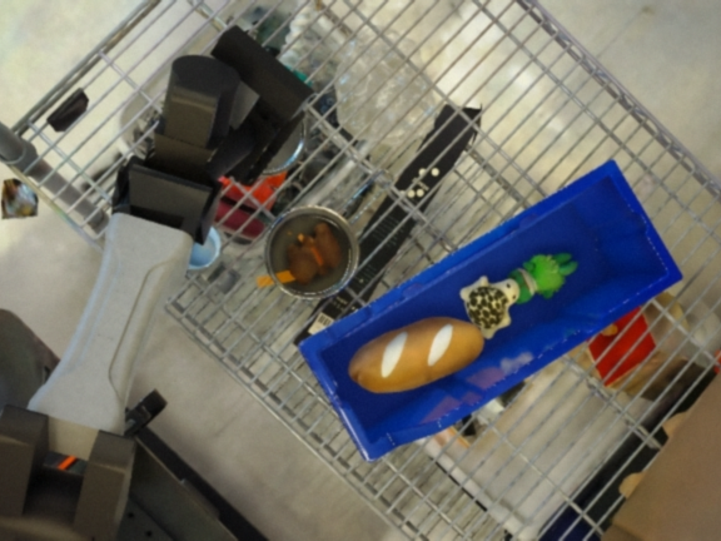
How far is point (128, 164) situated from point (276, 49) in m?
0.85

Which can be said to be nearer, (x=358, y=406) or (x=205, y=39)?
(x=358, y=406)

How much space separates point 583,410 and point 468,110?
49.7 centimetres

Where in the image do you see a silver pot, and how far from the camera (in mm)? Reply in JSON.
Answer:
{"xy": [277, 251], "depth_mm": 1079}

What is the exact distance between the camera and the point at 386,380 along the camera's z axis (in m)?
1.03

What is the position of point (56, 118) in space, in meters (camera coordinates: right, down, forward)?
(-0.318, -0.159, 1.071)

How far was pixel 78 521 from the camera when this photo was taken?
69.9cm

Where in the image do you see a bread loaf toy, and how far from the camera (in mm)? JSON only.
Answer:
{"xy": [418, 351], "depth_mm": 1025}

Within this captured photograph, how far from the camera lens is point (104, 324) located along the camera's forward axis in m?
0.73

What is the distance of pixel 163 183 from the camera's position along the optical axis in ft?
2.68

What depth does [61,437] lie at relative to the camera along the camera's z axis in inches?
27.92

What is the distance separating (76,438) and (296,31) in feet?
3.01

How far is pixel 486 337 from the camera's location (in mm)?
1081

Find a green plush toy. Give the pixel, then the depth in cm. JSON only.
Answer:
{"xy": [538, 273], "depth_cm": 107.2}

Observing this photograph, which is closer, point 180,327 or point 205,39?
point 180,327

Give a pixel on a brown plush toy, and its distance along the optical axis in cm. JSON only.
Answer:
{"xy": [319, 256], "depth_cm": 106.6}

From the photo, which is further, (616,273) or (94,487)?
(616,273)

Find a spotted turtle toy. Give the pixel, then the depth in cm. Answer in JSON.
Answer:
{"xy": [496, 297], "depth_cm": 106.0}

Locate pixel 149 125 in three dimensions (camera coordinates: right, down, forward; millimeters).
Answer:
(-328, -225, 1588)

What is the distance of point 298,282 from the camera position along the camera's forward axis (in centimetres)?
108.0

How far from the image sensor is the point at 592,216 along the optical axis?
3.522 ft

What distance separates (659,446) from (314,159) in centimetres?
76.6
